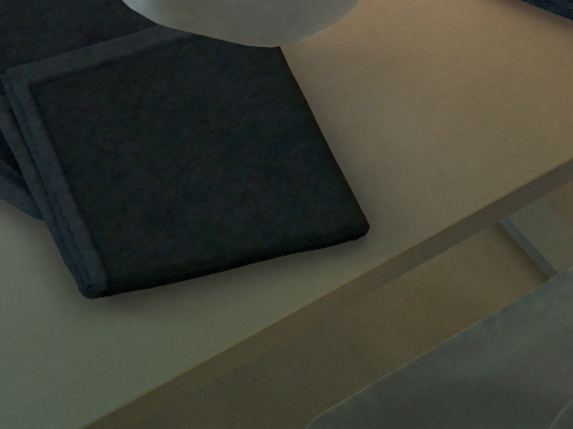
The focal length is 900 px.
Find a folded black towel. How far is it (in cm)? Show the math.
Pixel: (119, 193)
Edges: (33, 197), (313, 116)
Size in pixels = √((313 - 33)² + (197 - 116)²) = 291 px
Actual size ≈ 15.5 cm
Depth = focal length · actual size / size in pixels = 900 · 15.5 / 291 = 47.9 cm
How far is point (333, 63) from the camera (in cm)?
52.9
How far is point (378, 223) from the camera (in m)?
0.465
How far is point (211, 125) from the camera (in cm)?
48.4
